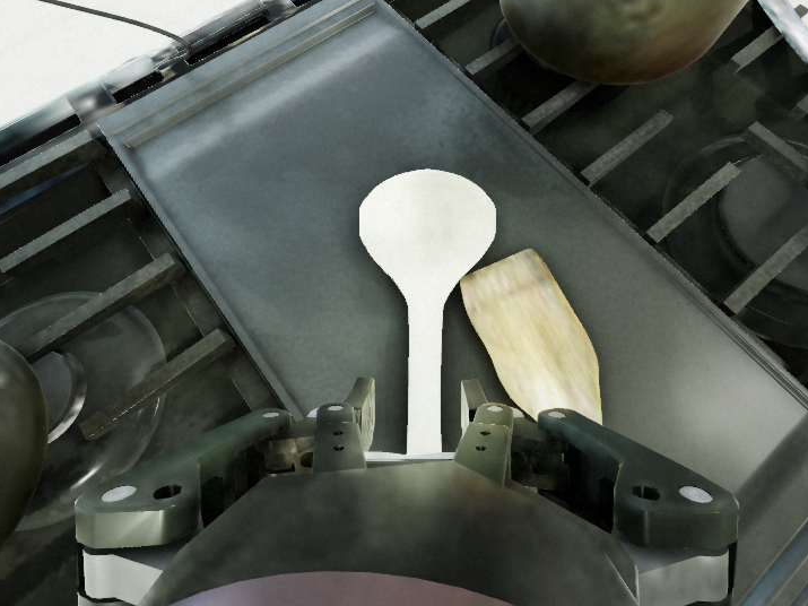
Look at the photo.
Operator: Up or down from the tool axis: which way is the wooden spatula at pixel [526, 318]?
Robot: It's up in the gripper's frame.
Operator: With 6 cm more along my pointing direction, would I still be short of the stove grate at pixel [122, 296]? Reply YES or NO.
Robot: YES
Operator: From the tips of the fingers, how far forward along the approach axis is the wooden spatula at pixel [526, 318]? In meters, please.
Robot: Something like 0.065 m.
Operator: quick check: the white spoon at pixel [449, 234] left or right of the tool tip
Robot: The white spoon at pixel [449, 234]? right.
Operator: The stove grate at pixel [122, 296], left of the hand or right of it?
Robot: Looks like left.
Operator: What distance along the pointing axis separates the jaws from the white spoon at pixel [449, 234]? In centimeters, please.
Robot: 9.2 cm ahead.
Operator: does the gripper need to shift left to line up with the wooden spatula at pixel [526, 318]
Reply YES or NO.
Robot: NO
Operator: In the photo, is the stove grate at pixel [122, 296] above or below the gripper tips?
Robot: In the photo, the stove grate at pixel [122, 296] is above the gripper tips.
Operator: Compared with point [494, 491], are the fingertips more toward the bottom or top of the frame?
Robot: The fingertips are nearer the top of the frame than point [494, 491].
